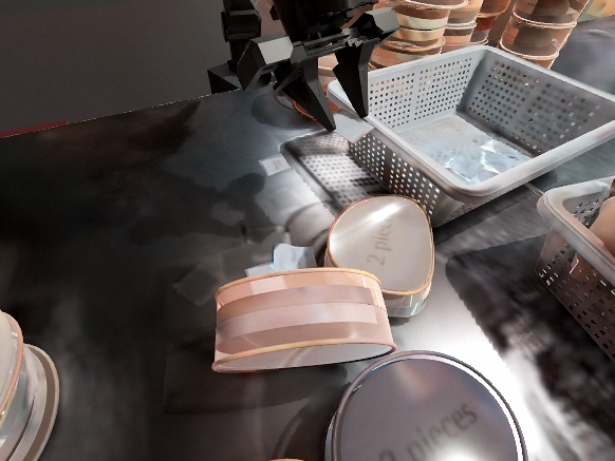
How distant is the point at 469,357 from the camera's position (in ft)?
1.185

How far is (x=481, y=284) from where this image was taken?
0.424 meters

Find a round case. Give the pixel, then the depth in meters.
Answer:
[290,311], 0.252 meters

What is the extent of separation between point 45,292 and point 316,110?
1.319 feet

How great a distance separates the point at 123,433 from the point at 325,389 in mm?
203

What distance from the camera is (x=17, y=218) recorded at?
17.85 inches

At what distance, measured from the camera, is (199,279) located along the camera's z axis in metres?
0.406

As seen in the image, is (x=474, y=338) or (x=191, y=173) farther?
(x=191, y=173)

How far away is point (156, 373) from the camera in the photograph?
0.330 metres

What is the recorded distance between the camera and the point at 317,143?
609mm

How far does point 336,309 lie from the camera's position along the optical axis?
0.830ft

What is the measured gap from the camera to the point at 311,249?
1.458ft

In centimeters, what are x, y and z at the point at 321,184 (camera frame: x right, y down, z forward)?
(2.4, -8.0, 53.6)

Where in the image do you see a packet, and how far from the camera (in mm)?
[504, 165], 584 mm

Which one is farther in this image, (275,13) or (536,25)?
(536,25)

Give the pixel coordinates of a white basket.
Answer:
(398, 152)

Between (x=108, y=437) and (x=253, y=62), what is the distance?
380mm

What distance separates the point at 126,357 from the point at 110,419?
0.060m

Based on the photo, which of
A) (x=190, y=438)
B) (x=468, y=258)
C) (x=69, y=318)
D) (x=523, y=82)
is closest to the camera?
(x=190, y=438)

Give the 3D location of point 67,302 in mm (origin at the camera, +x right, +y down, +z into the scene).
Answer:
(-298, 89, 375)
